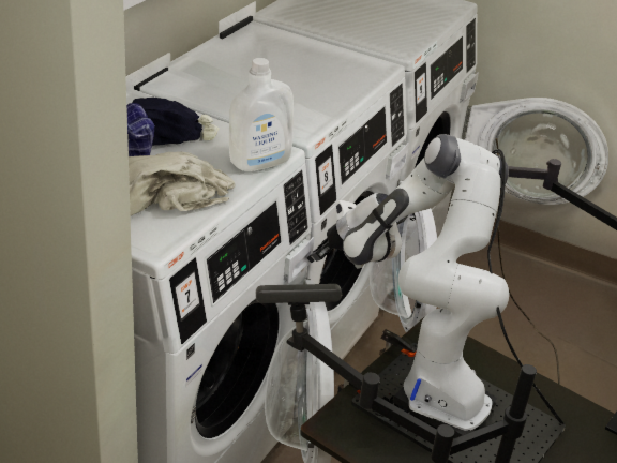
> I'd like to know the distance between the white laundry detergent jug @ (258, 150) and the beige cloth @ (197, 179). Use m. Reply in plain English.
Measured point to point, the white laundry detergent jug @ (258, 150) and the beige cloth @ (197, 179) are 0.20 m apart.
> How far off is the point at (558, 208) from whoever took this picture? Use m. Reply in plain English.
The photo places the point at (558, 208) at a depth of 4.13 m.
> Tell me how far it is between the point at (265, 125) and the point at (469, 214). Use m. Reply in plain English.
A string stretched from the point at (265, 125) to the point at (469, 214) would measure 0.62 m.
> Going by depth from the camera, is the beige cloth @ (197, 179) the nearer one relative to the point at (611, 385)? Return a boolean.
true
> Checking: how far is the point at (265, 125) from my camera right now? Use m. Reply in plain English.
The range from the camera to the point at (265, 125) is 2.46 m.
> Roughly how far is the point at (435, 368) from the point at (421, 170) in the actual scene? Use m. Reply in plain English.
A string stretched from the point at (435, 368) to the point at (421, 170) would measure 0.51 m.
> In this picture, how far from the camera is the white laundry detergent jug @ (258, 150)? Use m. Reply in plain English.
The estimated depth of the white laundry detergent jug @ (258, 150) from the camera is 2.49 m.
